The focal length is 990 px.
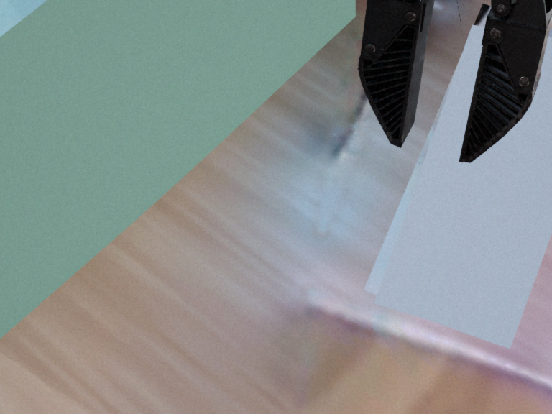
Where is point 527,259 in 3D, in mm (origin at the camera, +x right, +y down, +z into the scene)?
(113, 23, 447)

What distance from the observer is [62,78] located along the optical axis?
0.38 metres

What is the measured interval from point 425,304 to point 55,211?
167 mm

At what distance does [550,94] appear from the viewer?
19.27 inches

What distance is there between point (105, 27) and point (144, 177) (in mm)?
99

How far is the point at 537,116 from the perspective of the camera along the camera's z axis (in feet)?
1.59

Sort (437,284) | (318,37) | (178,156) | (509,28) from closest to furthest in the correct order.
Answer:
(509,28)
(437,284)
(178,156)
(318,37)

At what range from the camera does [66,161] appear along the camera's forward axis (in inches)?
16.28

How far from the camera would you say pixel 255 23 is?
0.46 metres

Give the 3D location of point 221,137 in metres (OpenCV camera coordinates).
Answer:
(-0.027, -0.035, 0.498)

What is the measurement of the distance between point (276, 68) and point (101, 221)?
11.8cm

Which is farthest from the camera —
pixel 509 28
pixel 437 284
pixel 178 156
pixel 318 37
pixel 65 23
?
pixel 318 37

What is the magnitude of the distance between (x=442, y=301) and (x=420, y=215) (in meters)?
0.04

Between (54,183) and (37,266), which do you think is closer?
(54,183)

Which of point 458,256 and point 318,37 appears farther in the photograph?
point 318,37

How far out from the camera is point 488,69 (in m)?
0.42

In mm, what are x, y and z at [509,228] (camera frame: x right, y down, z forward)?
(107, 10, 455)

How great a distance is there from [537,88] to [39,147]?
0.807 feet

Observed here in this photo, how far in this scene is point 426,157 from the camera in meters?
0.48

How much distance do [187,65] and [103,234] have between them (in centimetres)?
9.1

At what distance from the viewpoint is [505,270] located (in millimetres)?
445

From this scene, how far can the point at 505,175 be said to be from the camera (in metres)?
0.47

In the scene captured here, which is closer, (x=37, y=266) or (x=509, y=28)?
(x=509, y=28)
